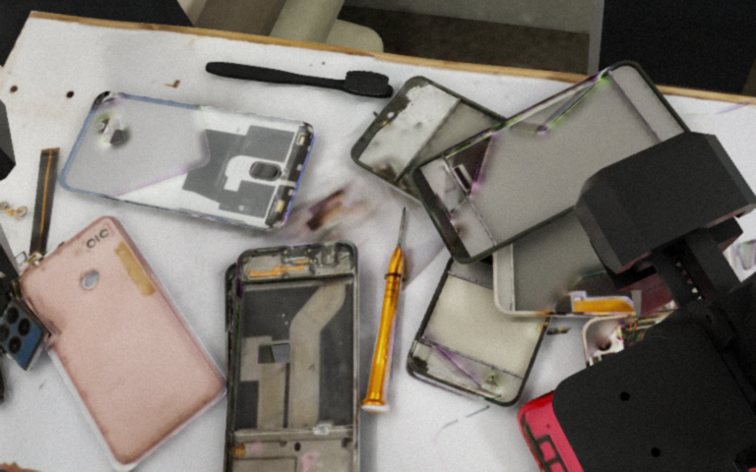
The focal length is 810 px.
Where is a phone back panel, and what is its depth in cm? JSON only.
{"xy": [219, 153], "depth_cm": 53.9}
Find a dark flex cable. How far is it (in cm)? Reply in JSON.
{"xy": [41, 203], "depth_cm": 55.8}
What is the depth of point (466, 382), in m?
0.451
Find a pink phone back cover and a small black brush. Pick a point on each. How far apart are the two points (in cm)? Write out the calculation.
Pink phone back cover: at (124, 350), depth ≈ 49.9 cm
Small black brush: at (367, 82), depth ≈ 53.0 cm
Offset in the image plane ≈ 22.7 cm
Depth offset = 53.0 − 49.9 = 3.1 cm
Distance = √(offset in the image plane² + depth offset²) = √(22.7² + 3.1²) = 22.9 cm
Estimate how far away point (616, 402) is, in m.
0.273
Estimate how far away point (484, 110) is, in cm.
51.3
